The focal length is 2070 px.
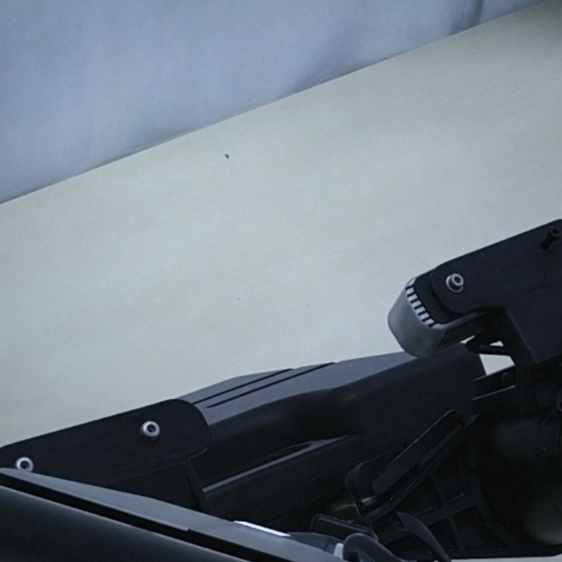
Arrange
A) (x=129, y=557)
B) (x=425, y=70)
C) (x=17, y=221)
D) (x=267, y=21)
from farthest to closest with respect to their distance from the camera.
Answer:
(x=425, y=70)
(x=267, y=21)
(x=17, y=221)
(x=129, y=557)

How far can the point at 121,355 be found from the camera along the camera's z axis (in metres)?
1.140

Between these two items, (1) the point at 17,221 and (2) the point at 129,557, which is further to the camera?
(1) the point at 17,221

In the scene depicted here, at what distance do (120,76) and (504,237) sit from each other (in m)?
0.258

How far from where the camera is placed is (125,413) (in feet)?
2.253

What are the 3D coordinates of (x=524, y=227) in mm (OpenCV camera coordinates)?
(151, -33, 1283)

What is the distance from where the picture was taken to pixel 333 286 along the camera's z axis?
121.2 cm

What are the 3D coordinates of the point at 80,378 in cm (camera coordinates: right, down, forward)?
(-10.9, 5.3, 111.9)

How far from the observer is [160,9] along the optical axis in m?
1.279

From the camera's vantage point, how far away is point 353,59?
1450mm

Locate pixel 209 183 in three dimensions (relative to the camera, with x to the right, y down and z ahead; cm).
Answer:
(-4.5, -6.1, 129.6)

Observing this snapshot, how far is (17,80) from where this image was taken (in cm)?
122.1

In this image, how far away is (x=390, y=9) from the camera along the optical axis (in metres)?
1.439

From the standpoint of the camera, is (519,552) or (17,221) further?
(17,221)

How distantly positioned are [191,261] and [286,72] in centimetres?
21.7

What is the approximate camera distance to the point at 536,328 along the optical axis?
2.503 ft

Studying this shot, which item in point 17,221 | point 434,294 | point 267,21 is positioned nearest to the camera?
point 434,294

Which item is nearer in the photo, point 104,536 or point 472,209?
point 104,536

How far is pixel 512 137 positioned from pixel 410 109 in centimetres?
7.2

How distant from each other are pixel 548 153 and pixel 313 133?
0.509ft

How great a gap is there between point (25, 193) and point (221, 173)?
0.413 ft

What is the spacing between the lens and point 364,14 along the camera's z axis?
1.431 meters

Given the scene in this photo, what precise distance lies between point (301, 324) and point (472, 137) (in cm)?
25.4
